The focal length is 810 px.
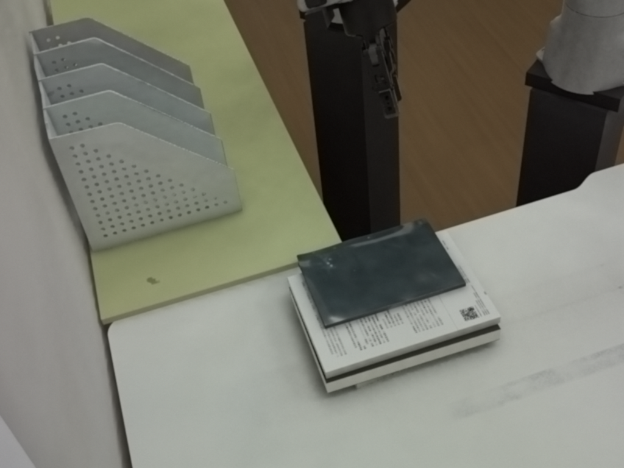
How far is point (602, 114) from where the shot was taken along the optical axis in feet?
4.571

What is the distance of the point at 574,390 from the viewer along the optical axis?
3.570 ft

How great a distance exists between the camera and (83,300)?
3.804ft

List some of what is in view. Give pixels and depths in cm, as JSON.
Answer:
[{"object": "white book", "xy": [379, 340], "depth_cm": 110.8}, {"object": "thin book", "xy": [415, 267], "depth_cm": 118.3}, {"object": "desk file rack", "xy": [109, 135], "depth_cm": 119.2}]

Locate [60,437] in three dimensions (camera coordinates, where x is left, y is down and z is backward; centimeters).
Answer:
(24.1, 19.5, -77.9)

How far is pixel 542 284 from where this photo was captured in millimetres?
1219

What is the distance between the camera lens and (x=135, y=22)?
1.859 m

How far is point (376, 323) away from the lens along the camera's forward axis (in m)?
1.130

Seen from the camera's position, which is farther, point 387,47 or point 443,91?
point 443,91

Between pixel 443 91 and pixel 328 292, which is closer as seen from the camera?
pixel 328 292

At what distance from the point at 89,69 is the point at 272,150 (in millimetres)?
354

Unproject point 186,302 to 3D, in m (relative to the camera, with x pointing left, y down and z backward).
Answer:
(0.195, 0.106, -1.258)

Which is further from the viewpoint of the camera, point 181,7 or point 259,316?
point 181,7

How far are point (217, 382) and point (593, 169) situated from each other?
797mm

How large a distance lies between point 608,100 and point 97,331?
36.16 inches

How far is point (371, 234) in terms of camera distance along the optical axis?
1.240 meters

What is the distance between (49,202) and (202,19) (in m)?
0.861

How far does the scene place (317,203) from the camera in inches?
53.85
